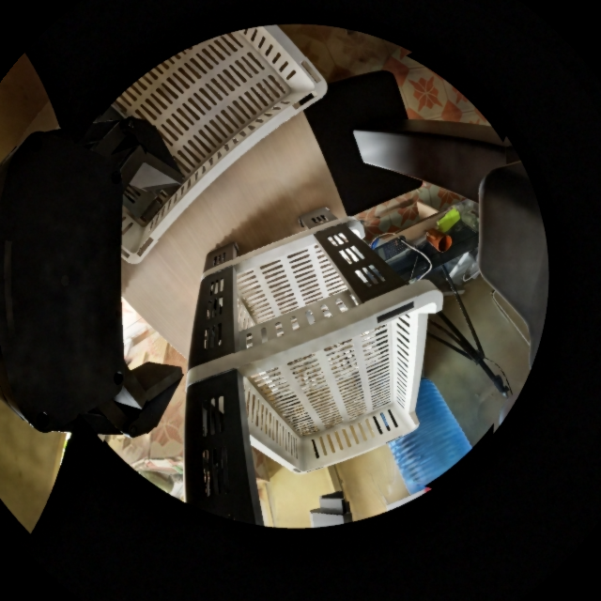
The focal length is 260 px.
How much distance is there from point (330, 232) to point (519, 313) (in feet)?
0.963

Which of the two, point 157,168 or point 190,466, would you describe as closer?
point 157,168

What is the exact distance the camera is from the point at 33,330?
0.037 metres

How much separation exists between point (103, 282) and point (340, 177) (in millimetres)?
1015

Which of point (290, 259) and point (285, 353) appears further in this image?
point (290, 259)

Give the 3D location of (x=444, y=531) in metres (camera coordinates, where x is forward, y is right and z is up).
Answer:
(0.009, 0.009, -0.014)

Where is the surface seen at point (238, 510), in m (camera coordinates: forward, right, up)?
(0.127, -0.041, -0.140)

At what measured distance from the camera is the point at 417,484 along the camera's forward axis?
569 millimetres

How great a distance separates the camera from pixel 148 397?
103 millimetres

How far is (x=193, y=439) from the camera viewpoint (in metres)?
0.178

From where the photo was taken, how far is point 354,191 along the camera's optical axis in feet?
3.198

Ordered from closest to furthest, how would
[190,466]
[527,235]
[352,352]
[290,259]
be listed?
[190,466], [527,235], [352,352], [290,259]

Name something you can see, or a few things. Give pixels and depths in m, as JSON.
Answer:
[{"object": "white basket", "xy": [282, 249], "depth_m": 0.391}, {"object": "black tripod light stand", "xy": [470, 355], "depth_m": 0.806}]

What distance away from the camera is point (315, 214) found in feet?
1.467

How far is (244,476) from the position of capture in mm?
146

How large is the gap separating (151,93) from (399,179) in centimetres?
99.9

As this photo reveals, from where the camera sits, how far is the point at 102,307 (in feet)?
0.210

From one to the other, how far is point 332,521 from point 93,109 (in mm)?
319
